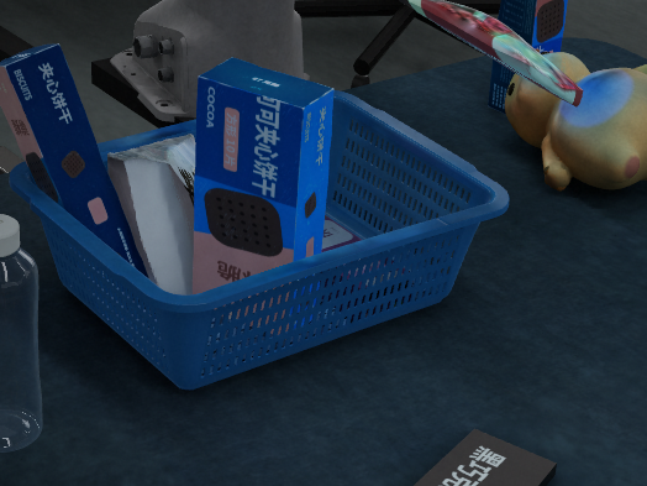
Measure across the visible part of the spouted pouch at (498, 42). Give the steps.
Physical size ≈ 2.7 cm
Edges: (490, 57), (508, 27)
Size in the image = √((508 − 490)² + (57 − 27)²) = 35 px
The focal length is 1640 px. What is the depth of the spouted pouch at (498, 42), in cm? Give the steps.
Distance = focal length × physical size / size in the image = 1640 × 2.7 / 35 = 126.5 cm
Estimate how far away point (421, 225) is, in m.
1.301
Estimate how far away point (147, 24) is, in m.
1.680
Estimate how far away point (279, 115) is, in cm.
123.8
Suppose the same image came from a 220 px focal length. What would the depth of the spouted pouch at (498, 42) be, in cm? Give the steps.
Distance = focal length × physical size / size in the image = 220 × 2.7 / 35 = 17.0 cm
